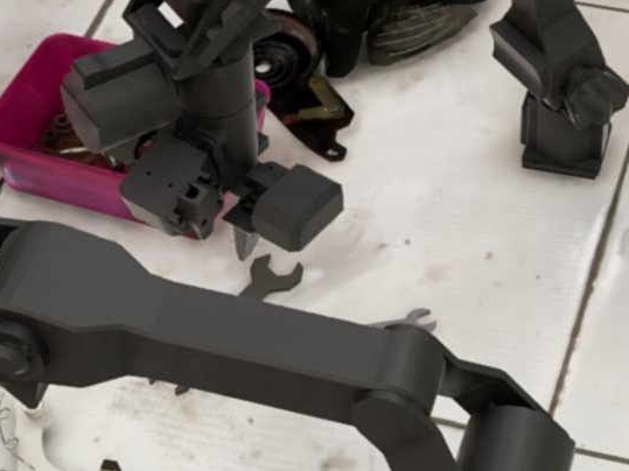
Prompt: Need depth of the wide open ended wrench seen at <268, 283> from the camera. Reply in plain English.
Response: The wide open ended wrench seen at <268, 283> is at a depth of 1.62 meters.

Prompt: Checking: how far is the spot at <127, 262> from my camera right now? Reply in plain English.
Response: The depth at the spot at <127, 262> is 1.02 meters.

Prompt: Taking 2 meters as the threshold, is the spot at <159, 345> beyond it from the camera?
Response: no

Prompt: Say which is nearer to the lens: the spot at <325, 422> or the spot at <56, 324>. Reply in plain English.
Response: Weighing the spot at <325, 422> against the spot at <56, 324> for camera distance, the nearer is the spot at <56, 324>.

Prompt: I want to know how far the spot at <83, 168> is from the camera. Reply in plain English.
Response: From the viewpoint of this photo, the spot at <83, 168> is 1.63 meters away.

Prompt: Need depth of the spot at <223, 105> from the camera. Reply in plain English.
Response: The estimated depth of the spot at <223, 105> from the camera is 1.42 meters.

